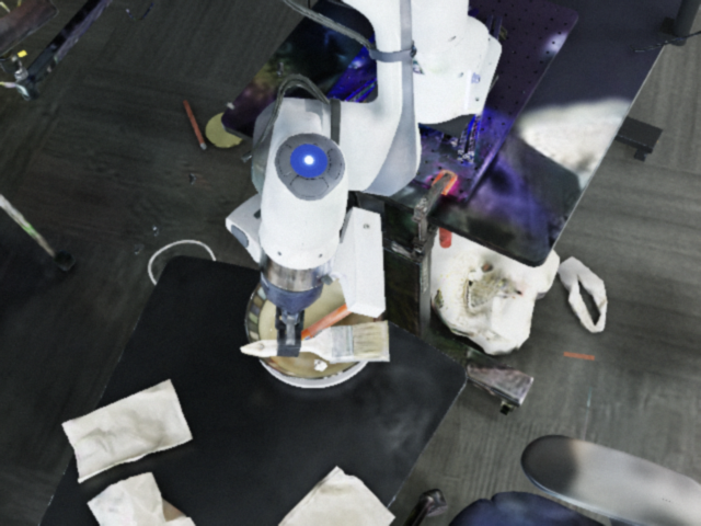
What is the distance between the camera and the paint brush near (x=368, y=345)?
(A) 119 cm
(B) 58 cm
=> A
How far away does the off-white cloth near (x=118, y=430) sit from the point where this was shot?
(A) 123 cm
(B) 241 cm
(C) 471 cm
(D) 63 cm
=> A
How far off is pixel (x=154, y=260) from whoever took this picture?
(A) 149 cm
(B) 224 cm
=> B
So how far away from us is pixel (x=397, y=477) in this picture?
(A) 117 cm
(B) 68 cm
=> A
